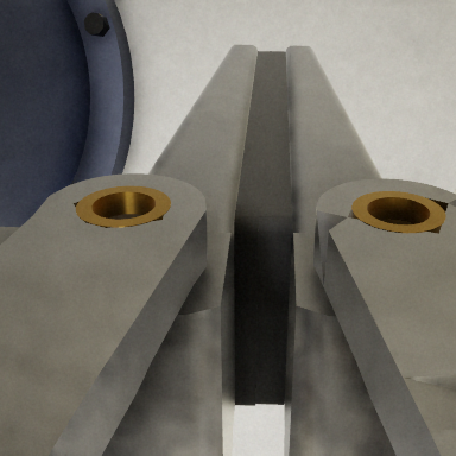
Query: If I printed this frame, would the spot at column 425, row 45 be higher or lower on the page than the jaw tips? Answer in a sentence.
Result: The spot at column 425, row 45 is higher in the frame.
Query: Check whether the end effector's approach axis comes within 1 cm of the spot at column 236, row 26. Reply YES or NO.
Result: NO
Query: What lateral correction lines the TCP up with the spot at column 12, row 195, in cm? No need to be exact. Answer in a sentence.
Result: With respect to the gripper tips, the lateral displacement of the spot at column 12, row 195 is 11 cm to the left.
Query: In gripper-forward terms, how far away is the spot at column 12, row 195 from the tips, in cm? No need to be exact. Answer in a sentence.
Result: The forward distance from the fingertips along the gripper's pointing direction to the spot at column 12, row 195 is 13 cm.
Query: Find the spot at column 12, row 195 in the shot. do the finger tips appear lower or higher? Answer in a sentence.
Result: In the shot, the finger tips appear higher than the spot at column 12, row 195.
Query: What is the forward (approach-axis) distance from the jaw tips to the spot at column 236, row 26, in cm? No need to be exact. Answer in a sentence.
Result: In the gripper's forward direction, the gap from the tips to the spot at column 236, row 26 measures 19 cm.
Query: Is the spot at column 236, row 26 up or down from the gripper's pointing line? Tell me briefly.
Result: Move down.
